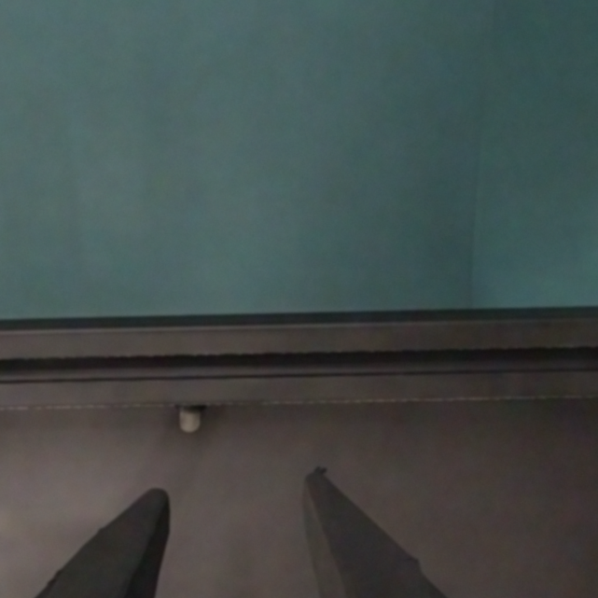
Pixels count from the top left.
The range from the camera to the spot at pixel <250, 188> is 17 cm.
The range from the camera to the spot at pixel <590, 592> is 23 cm.
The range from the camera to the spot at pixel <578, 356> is 18 cm.
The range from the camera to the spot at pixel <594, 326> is 17 cm.
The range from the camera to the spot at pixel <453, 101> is 17 cm.
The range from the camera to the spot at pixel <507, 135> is 17 cm.
